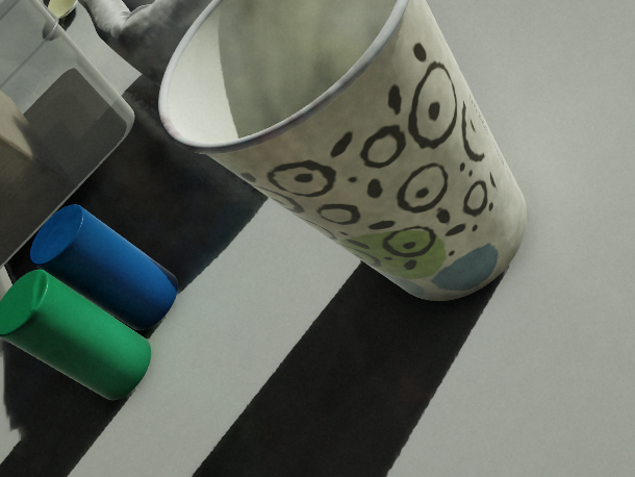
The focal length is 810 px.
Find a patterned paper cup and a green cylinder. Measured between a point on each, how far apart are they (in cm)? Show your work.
Patterned paper cup: at (359, 53), depth ≈ 29.1 cm
Green cylinder: at (87, 336), depth ≈ 32.7 cm
Difference in the image plane ≈ 15.7 cm
Depth difference = 32.7 - 29.1 = 3.6 cm
Total distance = √(difference in the image plane² + depth difference²) = √(15.7² + 3.6²) = 16.1 cm
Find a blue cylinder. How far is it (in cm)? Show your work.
Location: (144, 299)
Edges: (43, 226), (169, 310)
Apparent size = √((169 - 43)² + (310 - 226)²) = 151 px
Physical size ≈ 6.6 cm
Distance from the camera = focal length × physical size / apparent size = 810 × 6.6 / 151 = 35.4 cm
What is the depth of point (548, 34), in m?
0.349
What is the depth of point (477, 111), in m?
0.260
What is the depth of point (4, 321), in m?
0.317
